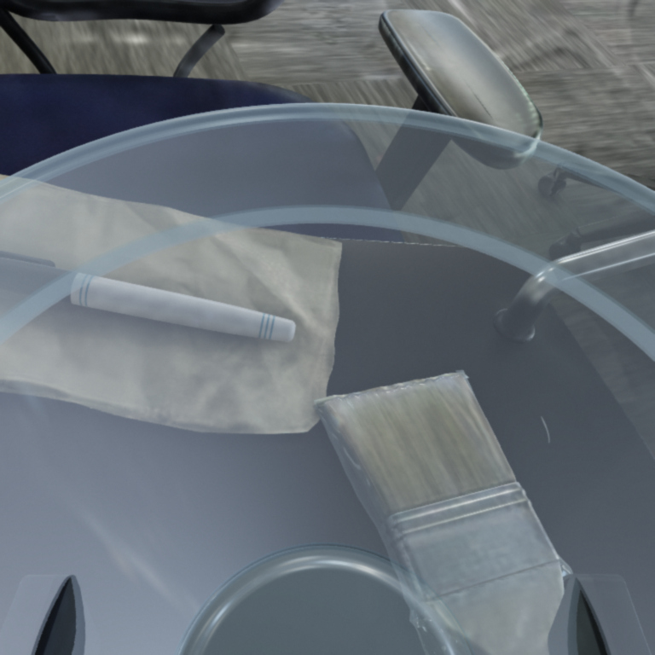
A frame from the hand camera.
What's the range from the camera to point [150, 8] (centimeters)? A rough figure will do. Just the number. 80
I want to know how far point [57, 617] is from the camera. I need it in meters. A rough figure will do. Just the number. 0.09
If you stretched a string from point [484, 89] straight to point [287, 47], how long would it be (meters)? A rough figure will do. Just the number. 1.31
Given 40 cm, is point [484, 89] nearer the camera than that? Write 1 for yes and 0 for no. 0
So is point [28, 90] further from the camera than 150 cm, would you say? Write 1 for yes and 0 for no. 0
